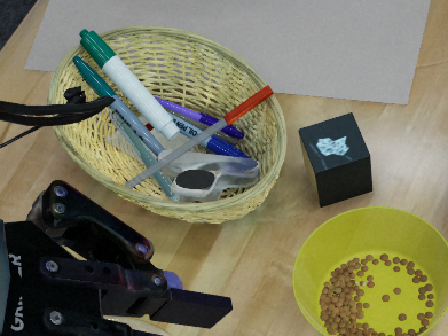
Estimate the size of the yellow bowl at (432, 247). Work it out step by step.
Real span ≈ 11.8 cm
Edges: (319, 333), (429, 223)
Span in the image = √((429 - 319)² + (333 - 223)²) = 156 px
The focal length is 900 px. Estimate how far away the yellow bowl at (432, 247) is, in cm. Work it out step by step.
Distance = focal length × real span / span in the image = 900 × 11.8 / 156 = 68.1 cm
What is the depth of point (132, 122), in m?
0.79
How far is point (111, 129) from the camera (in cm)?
83.2
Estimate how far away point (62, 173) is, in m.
0.82
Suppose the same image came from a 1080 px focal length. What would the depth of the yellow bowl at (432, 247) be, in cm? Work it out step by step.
Distance = focal length × real span / span in the image = 1080 × 11.8 / 156 = 81.7 cm
